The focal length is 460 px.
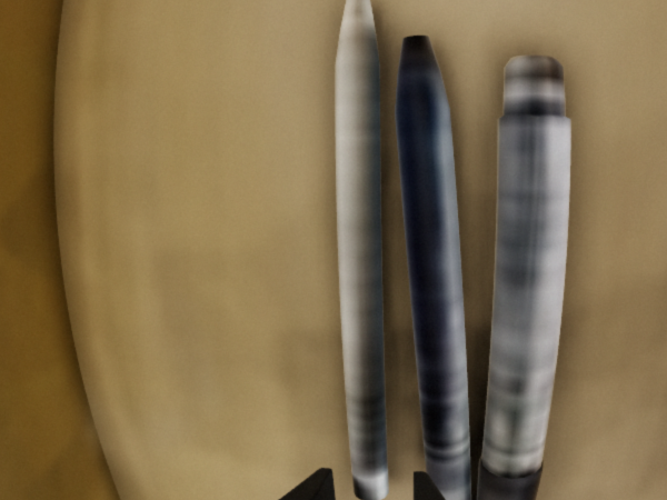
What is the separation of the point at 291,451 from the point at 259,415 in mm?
16

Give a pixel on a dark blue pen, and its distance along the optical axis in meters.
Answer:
(439, 380), 0.112 meters

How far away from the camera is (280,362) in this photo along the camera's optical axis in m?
0.132

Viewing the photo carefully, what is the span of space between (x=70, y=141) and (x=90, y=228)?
0.027 meters

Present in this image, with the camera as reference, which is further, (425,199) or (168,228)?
(168,228)

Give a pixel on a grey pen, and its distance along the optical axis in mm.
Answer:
(359, 216), 108 mm

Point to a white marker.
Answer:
(510,410)

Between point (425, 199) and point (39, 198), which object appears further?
point (39, 198)

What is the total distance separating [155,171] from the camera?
0.410ft

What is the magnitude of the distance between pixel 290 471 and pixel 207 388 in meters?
0.038

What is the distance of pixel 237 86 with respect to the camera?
11.6cm

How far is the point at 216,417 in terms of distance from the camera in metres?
0.141

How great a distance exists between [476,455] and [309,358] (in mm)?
60

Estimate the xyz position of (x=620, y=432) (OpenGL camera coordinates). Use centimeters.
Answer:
(8.9, -6.3, -12.2)

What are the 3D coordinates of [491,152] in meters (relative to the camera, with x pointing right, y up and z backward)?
(0.040, 0.024, -0.109)

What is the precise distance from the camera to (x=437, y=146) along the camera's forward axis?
9.9 cm

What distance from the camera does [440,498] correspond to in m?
0.084

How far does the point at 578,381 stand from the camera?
0.394ft

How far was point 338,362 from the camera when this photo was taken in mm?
129
